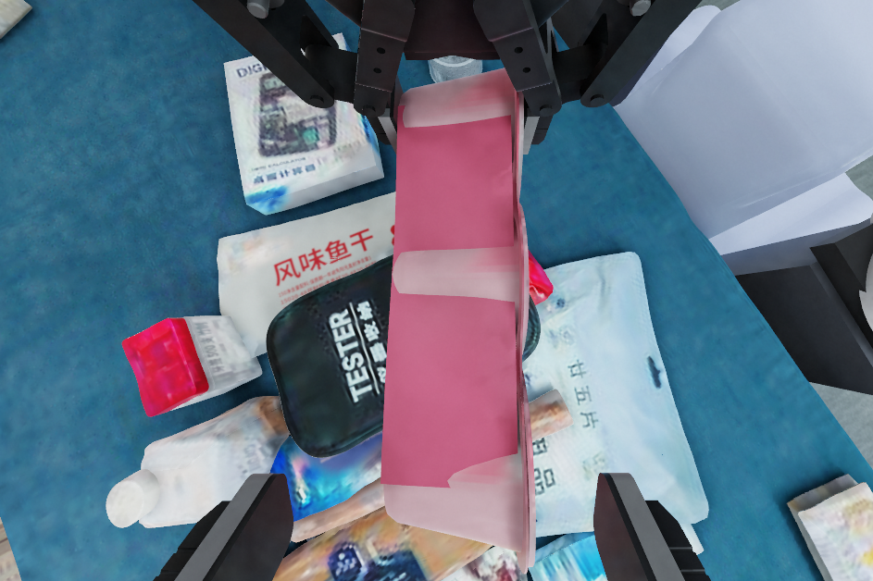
gripper cam: up or down to line up with the brown stick near (370, 502)?
Answer:
Down
How far ahead along the tool axis is the brown stick near (370, 502) from the TCP?
Answer:
150mm
Left or right of the gripper: the red-lidded white box near (167, 373)?
Answer:
Left
